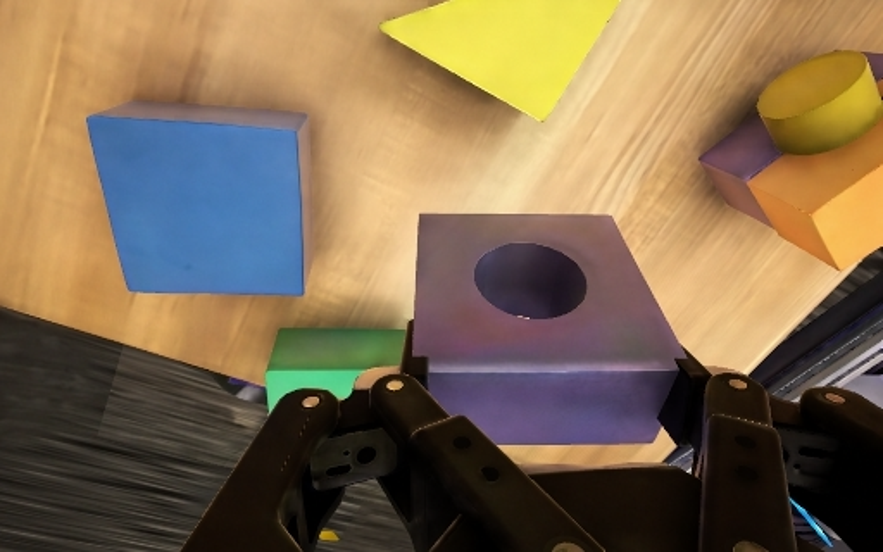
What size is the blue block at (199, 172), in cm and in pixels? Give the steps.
Physical size ≈ 7.9 cm
Endpoints: (197, 293), (201, 105)
Size in pixels = √((201 - 197)² + (293 - 105)²) = 188 px
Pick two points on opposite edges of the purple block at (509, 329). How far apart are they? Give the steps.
Physical size ≈ 7.4 cm
Endpoints: (413, 329), (670, 329)
Size in pixels = 670 - 413 = 257 px
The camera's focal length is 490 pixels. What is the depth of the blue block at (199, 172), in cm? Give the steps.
Depth = focal length × physical size / size in pixels = 490 × 7.9 / 188 = 20.6 cm
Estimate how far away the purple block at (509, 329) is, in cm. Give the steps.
Depth = focal length × physical size / size in pixels = 490 × 7.4 / 257 = 14.1 cm
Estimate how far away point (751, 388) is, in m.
0.113
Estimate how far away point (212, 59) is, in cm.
20.6
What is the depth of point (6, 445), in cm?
150.3
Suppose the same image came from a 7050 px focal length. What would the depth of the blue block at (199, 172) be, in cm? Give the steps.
Depth = focal length × physical size / size in pixels = 7050 × 7.9 / 188 = 296.2 cm
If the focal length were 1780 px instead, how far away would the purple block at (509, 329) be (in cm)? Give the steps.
Depth = focal length × physical size / size in pixels = 1780 × 7.4 / 257 = 51.3 cm
